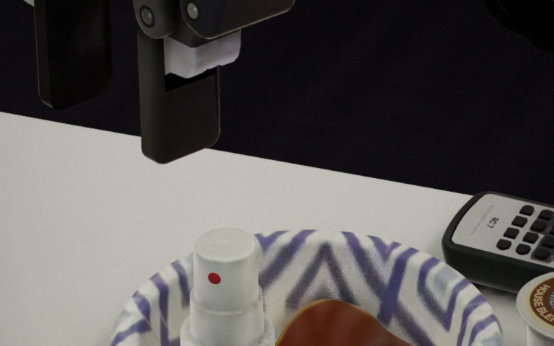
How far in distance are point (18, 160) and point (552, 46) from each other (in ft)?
1.30

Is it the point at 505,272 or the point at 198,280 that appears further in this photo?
the point at 505,272

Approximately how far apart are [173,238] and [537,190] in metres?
1.51

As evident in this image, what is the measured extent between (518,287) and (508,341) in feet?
0.10

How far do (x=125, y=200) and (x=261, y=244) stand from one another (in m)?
0.12

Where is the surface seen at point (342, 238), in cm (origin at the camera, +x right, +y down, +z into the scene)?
(2.7, 2.7, 85.3)

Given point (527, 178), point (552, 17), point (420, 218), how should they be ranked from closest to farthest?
point (420, 218) < point (552, 17) < point (527, 178)

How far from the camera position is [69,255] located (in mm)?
916

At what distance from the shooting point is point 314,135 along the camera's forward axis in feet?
8.23

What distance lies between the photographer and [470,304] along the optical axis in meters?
0.81

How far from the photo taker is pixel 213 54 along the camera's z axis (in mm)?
514

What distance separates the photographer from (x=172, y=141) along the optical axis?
532 millimetres

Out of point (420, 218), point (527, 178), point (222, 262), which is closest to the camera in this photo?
point (222, 262)

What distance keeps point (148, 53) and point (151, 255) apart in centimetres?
40.3

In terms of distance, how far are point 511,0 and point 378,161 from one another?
122.2 centimetres

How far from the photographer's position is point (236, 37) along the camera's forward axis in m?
0.52

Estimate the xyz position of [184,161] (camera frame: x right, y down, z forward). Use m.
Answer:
(-0.044, -0.006, 0.985)

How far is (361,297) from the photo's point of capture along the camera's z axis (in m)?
0.85

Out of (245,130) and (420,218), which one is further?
(245,130)

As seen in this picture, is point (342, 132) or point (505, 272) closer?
point (505, 272)

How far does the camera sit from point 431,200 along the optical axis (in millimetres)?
953

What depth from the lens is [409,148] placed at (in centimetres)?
248.1

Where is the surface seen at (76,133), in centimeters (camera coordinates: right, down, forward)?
(-9.8, -1.9, 100.9)
